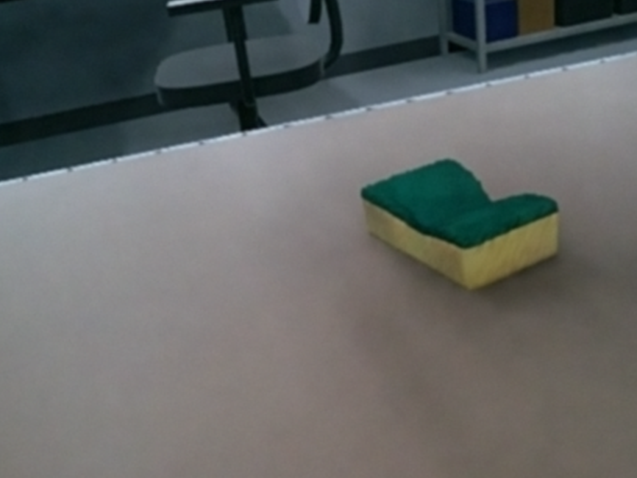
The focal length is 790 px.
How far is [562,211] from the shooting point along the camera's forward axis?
19.24 inches

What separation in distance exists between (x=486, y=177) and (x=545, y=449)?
10.90 inches

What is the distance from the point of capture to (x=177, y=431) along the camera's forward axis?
1.127 feet

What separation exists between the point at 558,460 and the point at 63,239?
378 millimetres

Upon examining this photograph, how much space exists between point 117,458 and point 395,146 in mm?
374

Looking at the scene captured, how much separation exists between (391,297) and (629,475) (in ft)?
0.53

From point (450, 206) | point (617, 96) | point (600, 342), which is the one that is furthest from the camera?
point (617, 96)

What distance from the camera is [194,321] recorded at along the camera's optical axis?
0.43 meters

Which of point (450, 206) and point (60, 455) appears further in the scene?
point (450, 206)

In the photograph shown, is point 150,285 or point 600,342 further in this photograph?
point 150,285

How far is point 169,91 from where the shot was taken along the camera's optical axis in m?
2.02

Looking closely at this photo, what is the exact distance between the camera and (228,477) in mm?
314

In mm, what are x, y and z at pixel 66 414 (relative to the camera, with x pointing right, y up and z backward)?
(-118, -82, -365)

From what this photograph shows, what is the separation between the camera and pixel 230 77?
2.03 m

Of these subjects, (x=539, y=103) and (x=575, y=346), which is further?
(x=539, y=103)

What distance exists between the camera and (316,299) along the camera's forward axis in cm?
43.2

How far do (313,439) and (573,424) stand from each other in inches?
4.14

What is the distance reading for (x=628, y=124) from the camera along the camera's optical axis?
60.8cm

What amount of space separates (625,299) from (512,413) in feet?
0.35

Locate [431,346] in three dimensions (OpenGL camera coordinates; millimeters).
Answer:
(54, -51, -378)

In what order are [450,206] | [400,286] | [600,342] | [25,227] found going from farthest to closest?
1. [25,227]
2. [450,206]
3. [400,286]
4. [600,342]

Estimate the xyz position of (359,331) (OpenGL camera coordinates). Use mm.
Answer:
(21, -47, -397)

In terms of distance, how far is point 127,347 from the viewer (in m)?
0.41
